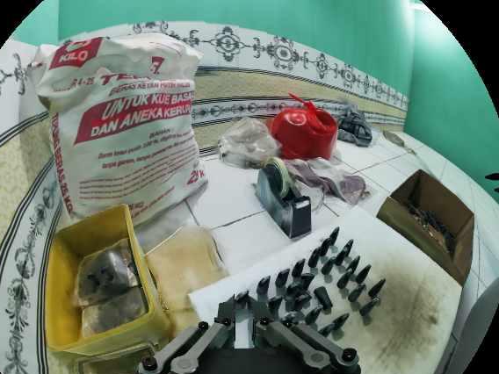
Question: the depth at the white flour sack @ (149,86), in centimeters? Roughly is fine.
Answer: approximately 25 centimeters

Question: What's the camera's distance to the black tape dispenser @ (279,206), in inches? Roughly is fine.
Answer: approximately 15 inches

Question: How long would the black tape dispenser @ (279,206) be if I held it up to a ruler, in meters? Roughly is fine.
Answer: approximately 0.18 meters

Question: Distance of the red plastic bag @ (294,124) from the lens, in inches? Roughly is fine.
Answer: approximately 23 inches

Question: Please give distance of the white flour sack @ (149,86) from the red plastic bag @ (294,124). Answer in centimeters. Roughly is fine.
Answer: approximately 50 centimeters

